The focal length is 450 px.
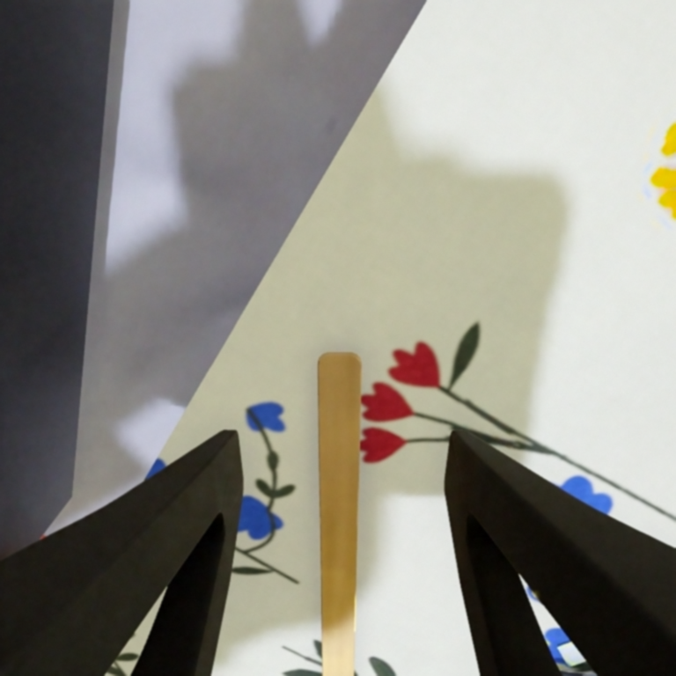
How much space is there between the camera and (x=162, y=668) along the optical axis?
61mm

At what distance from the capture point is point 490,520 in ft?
0.204

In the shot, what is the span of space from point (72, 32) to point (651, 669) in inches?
9.59

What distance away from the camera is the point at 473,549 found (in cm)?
7.1

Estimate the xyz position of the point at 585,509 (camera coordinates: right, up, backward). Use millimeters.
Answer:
(27, -19, -50)

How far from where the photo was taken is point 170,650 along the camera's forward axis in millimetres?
62

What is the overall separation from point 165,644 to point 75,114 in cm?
21.3

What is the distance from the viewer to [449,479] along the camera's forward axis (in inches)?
3.30

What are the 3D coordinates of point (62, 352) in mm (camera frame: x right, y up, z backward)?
(-148, -8, -243)

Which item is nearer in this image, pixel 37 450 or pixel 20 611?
pixel 20 611

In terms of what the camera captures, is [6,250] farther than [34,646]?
Yes

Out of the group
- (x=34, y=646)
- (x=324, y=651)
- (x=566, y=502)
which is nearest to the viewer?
(x=34, y=646)

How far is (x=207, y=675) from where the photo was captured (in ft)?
0.217

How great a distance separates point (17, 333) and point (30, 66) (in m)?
0.106

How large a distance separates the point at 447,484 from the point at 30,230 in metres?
0.194

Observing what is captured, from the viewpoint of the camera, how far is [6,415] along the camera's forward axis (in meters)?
0.207

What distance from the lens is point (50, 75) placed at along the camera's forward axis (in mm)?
174
